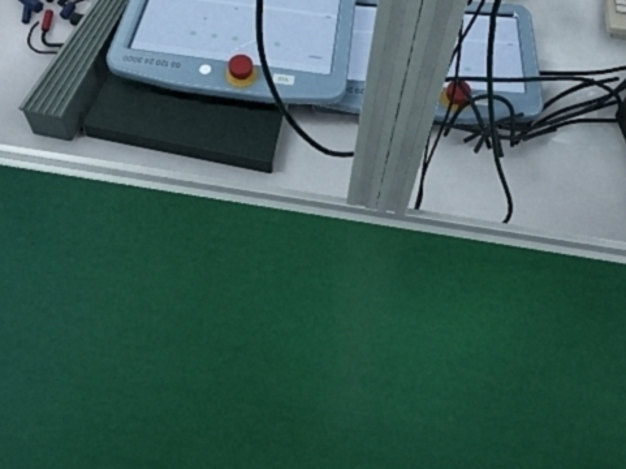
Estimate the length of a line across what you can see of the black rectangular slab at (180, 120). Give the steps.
Physical span ≈ 24.4 cm
Endpoints: (92, 102), (279, 141)
Span in pixels = √((279 − 92)² + (141 − 102)²) = 191 px
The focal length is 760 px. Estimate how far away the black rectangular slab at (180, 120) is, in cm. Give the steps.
Distance from the camera = focal length × physical span ÷ span in pixels = 760 × 24.4 ÷ 191 = 97.1 cm
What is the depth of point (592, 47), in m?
1.10
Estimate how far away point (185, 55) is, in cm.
96.3
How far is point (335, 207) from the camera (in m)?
0.62
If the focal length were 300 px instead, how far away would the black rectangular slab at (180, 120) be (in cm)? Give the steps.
Distance from the camera = focal length × physical span ÷ span in pixels = 300 × 24.4 ÷ 191 = 38.3 cm
